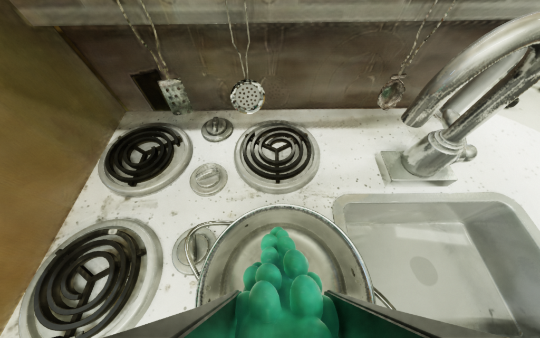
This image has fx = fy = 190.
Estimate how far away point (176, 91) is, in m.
0.244
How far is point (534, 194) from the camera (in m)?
0.259
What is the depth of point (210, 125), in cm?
31.1
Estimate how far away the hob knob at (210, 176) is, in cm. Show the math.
Physical size ≈ 3.5 cm
Edges: (195, 176), (220, 176)
Size in pixels = 220 - 195 = 25 px
Distance from the camera = focal length * physical size / size in pixels = 190 * 3.5 / 25 = 26.6 cm
